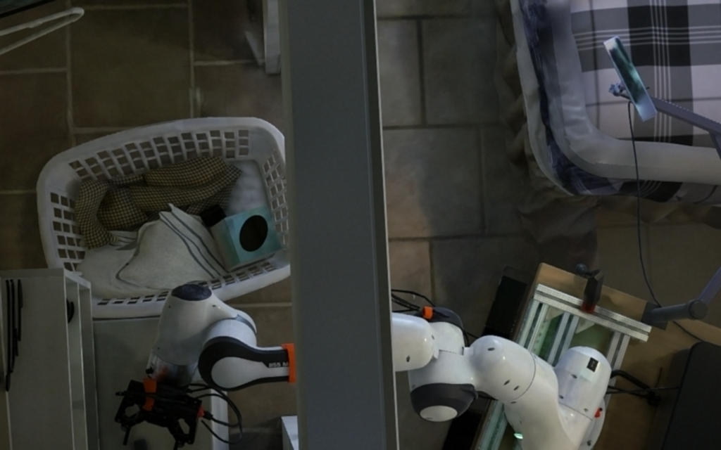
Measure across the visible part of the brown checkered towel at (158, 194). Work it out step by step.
Physical size ≈ 41.4 cm
Opposite edges: (77, 218), (242, 171)
Apparent size = √((242 − 77)² + (218 − 171)²) = 172 px
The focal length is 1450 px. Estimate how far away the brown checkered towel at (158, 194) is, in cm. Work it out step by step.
Depth = focal length × physical size ÷ apparent size = 1450 × 41.4 ÷ 172 = 349.0 cm
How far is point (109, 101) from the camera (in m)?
3.608
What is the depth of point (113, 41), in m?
3.623
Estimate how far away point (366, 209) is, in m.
1.993
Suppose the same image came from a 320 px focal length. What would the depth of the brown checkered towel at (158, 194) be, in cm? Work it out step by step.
Depth = focal length × physical size ÷ apparent size = 320 × 41.4 ÷ 172 = 77.0 cm
